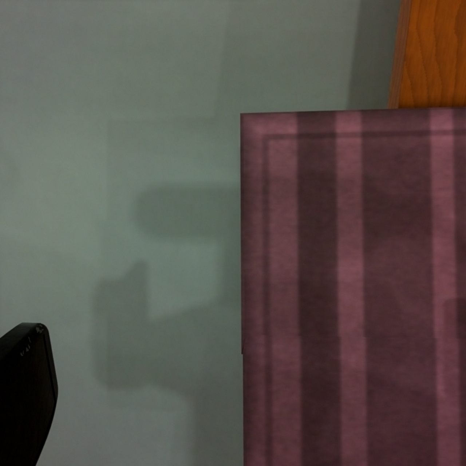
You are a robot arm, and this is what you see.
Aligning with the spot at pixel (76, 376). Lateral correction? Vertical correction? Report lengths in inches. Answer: 3.5 in left; 4.0 in down.
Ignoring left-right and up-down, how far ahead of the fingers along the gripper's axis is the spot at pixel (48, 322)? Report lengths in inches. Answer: 5.1 in.
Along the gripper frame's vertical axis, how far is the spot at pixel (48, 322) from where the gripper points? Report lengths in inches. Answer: 3.1 in down.
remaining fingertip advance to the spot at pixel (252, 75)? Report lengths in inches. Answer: 6.9 in.
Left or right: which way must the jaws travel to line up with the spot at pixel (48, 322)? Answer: Left.
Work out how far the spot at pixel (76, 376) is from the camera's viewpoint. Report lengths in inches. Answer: 10.7 in.
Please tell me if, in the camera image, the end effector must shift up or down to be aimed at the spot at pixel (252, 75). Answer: Up.
